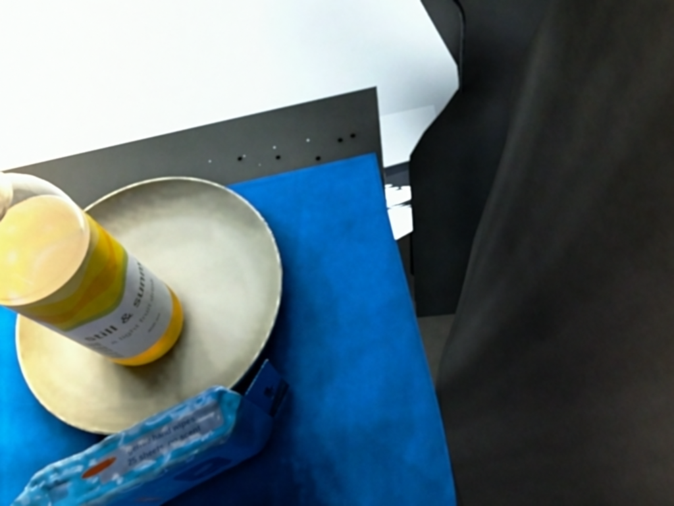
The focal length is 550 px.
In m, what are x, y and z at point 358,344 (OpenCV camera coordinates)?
(0.015, 0.064, 0.387)

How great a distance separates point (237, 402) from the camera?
0.999ft

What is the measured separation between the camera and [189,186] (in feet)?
1.46

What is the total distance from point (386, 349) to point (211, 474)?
0.455ft

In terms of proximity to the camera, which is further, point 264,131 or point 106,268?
point 264,131

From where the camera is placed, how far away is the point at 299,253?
0.43 meters

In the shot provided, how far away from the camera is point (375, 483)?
13.62 inches

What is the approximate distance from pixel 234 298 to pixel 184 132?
0.18 m

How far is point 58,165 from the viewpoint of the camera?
1.659 feet

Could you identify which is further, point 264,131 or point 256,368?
point 264,131

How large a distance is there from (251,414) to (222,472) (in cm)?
6.5

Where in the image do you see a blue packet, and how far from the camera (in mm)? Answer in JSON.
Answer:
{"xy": [139, 469], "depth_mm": 301}

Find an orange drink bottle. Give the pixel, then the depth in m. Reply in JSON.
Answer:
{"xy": [141, 321], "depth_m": 0.353}

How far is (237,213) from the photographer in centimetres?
43.6

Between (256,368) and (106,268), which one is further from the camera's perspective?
(256,368)

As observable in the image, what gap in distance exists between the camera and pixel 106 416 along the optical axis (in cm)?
38.1

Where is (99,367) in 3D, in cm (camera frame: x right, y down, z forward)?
(-17.5, 8.4, 40.6)

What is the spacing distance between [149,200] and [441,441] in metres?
0.29

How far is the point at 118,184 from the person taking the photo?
48.6cm
